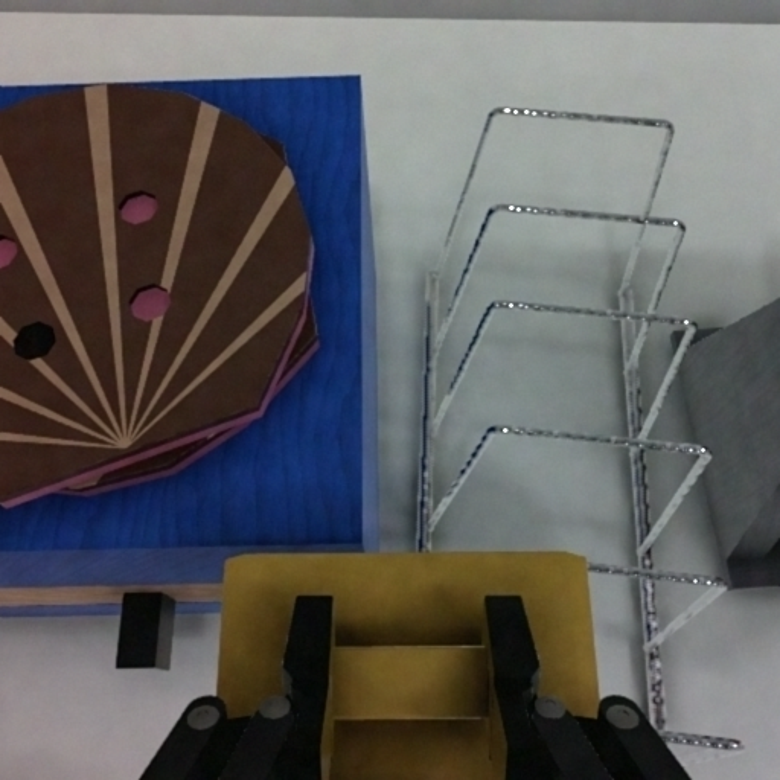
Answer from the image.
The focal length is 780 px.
To line up with the silver wire plate shelf located at (654, 668), the gripper must shift right.
For the striped brown disc located at (154, 395) versus the pink disc located at (133, 214), the item nearer the tool tip is the striped brown disc.
The z-distance from the camera to the silver wire plate shelf located at (654, 668) is 27.0 cm.
In image space, the end effector points at the silver wire plate shelf located at (654, 668) after moving down.
